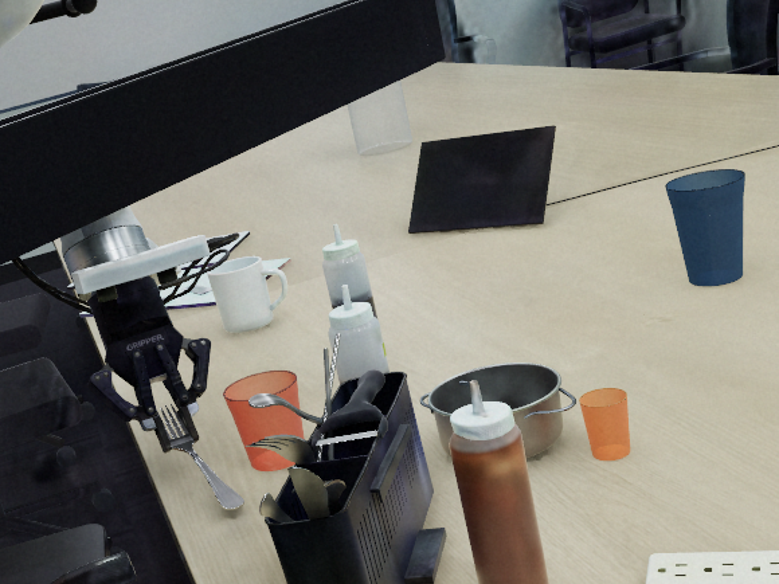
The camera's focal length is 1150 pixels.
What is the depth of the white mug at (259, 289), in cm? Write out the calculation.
True size ≈ 10.3 cm
Opposite edges: (216, 302), (287, 281)
Apparent size = √((287 − 216)² + (302 − 281)²) = 74 px
Depth = focal length × true size / apparent size = 1150 × 10.3 / 74 = 160.1 cm
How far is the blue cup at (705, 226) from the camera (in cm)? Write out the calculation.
True size ≈ 13.8 cm
Opposite edges: (705, 170), (705, 285)
Apparent size = 285 − 170 = 115 px
Depth = focal length × true size / apparent size = 1150 × 13.8 / 115 = 138.0 cm
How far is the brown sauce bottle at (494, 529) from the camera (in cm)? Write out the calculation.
True size ≈ 4.6 cm
Opposite edges: (469, 534), (537, 521)
Apparent size = √((537 − 469)² + (534 − 521)²) = 69 px
Depth = focal length × true size / apparent size = 1150 × 4.6 / 69 = 76.7 cm
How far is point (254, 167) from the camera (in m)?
2.94
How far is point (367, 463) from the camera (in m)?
0.82
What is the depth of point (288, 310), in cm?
164.8
